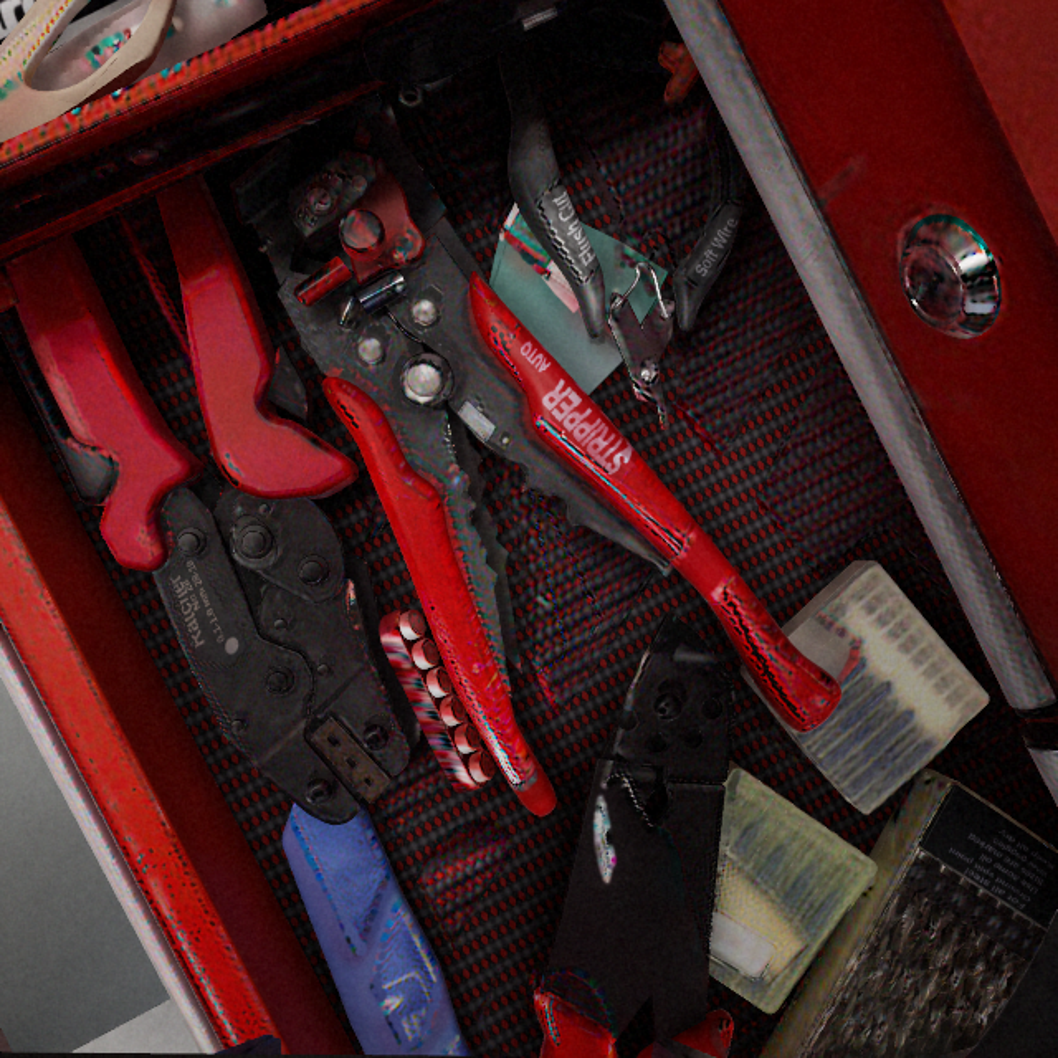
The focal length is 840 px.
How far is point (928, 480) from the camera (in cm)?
16.8
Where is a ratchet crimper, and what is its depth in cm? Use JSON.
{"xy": [212, 561], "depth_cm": 21.6}
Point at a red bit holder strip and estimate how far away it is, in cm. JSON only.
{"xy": [407, 652], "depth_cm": 21.9}
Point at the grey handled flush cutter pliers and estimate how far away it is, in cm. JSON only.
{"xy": [630, 334], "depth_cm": 23.2}
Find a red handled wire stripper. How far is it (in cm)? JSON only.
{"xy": [390, 308], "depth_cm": 21.7}
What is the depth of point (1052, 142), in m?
0.108
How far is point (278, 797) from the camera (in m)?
0.230
